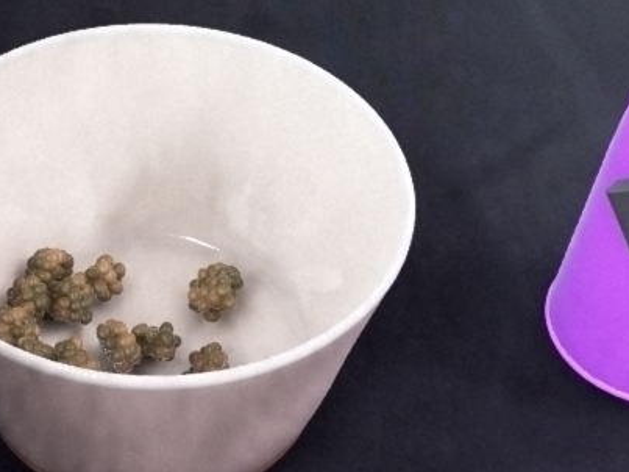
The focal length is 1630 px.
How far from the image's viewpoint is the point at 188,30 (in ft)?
1.50

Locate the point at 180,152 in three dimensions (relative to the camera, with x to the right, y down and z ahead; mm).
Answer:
(-39, -24, 475)

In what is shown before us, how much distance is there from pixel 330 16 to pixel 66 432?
24.0 centimetres

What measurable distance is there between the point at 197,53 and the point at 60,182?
55 mm

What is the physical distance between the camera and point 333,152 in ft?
1.48

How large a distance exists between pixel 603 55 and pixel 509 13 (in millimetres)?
39

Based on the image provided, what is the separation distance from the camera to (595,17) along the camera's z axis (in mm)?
601

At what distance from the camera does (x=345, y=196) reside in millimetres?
449

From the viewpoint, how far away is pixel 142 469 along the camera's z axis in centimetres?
40.6

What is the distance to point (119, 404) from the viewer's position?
374 mm

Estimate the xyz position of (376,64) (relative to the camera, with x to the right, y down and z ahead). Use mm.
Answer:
(22, -60, 570)

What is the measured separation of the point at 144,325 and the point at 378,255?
70mm

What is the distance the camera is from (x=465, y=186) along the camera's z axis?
529mm

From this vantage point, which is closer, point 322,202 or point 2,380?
point 2,380

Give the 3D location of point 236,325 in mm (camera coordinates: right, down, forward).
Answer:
(-22, 26, 466)

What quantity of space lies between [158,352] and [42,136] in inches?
2.75

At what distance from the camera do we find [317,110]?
0.45 m

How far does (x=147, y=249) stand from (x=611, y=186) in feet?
0.47

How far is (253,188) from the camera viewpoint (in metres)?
0.47
